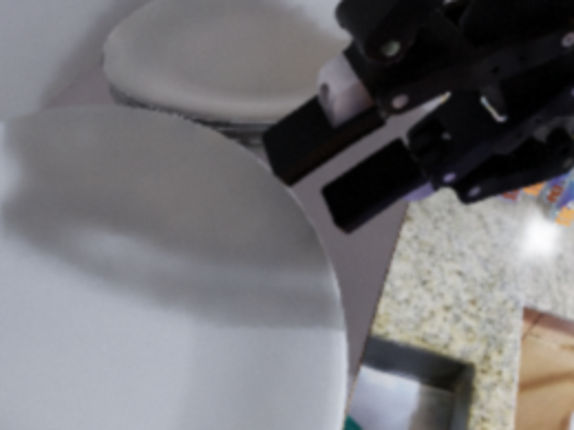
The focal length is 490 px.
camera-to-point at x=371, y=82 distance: 6 inches
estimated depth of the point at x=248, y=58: 13 inches
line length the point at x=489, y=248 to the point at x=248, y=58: 38 inches
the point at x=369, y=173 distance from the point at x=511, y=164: 2 inches
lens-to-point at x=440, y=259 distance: 43 inches
